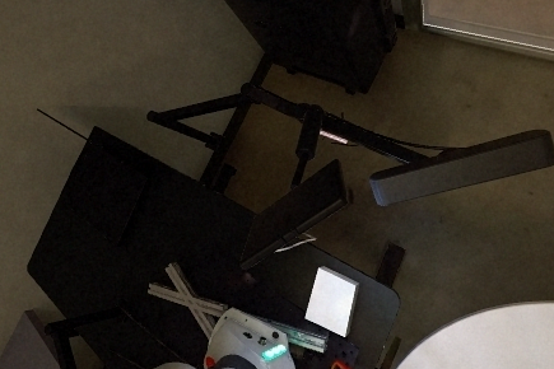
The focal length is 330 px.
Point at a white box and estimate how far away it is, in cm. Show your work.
Position in the image: (326, 293)
Opposite edges: (310, 295), (353, 306)
Size in the image = √((353 − 310)² + (306 − 295)²) = 44 px
True size ≈ 9.2 cm
Depth = focal length × true size / size in the image = 330 × 9.2 / 44 = 69.0 cm
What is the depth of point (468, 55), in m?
1.539
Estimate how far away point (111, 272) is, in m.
1.046
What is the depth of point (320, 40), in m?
1.244
